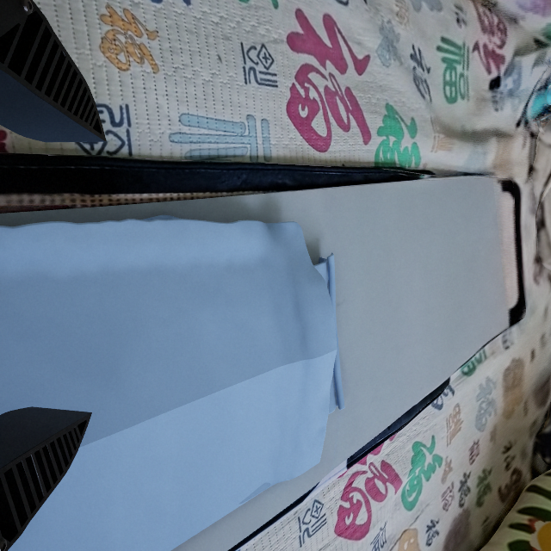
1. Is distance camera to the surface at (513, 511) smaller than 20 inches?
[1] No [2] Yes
1
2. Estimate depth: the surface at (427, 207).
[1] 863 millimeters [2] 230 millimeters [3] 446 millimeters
1
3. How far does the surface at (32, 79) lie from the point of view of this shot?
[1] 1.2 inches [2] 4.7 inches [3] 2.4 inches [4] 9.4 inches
2
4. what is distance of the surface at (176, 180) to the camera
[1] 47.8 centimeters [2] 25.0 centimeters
1
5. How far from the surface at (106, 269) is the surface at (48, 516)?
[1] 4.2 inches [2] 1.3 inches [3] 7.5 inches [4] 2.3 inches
3
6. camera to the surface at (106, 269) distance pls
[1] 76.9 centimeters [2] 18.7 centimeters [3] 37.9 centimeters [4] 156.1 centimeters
3
